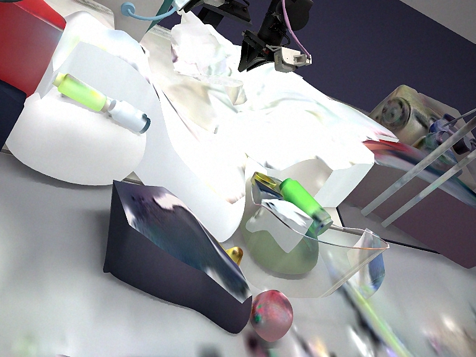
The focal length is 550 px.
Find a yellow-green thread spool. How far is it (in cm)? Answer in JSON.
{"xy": [79, 87], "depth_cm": 87.3}
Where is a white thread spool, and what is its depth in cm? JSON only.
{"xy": [132, 115], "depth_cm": 91.5}
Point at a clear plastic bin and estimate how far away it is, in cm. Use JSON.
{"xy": [309, 274], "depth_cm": 103.1}
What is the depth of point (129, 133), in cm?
92.7
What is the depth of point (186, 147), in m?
1.02
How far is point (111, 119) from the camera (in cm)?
91.0
